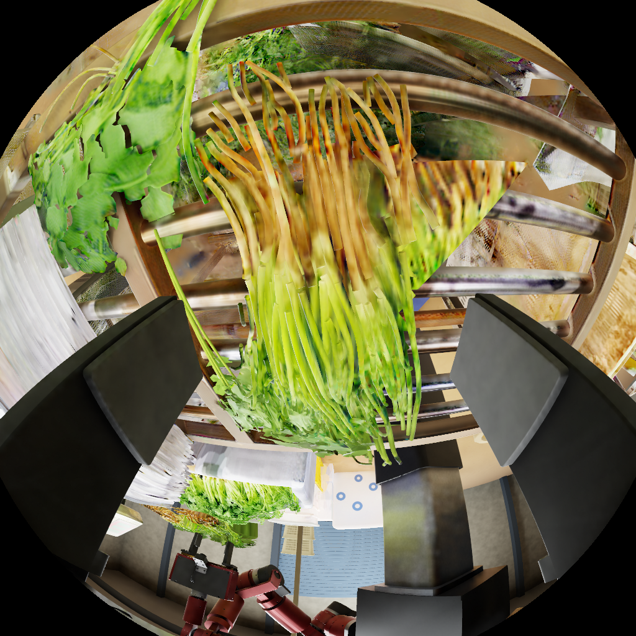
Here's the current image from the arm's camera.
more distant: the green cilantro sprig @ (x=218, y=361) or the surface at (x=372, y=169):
The green cilantro sprig @ (x=218, y=361).
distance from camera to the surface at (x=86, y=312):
17 cm.
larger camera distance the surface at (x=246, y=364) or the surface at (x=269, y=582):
The surface at (x=269, y=582).
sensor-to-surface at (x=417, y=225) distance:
12 cm.
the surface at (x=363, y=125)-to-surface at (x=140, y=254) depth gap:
4 cm.
